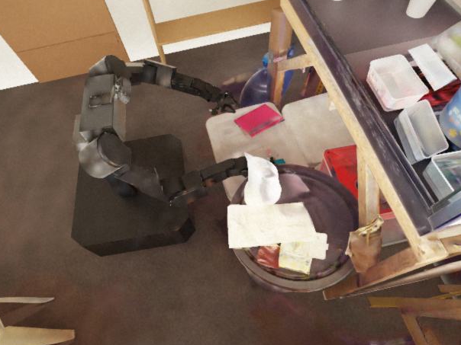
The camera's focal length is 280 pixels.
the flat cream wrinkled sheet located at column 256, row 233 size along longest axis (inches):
11.6
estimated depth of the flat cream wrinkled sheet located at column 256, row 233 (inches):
38.6
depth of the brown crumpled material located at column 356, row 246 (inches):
34.3
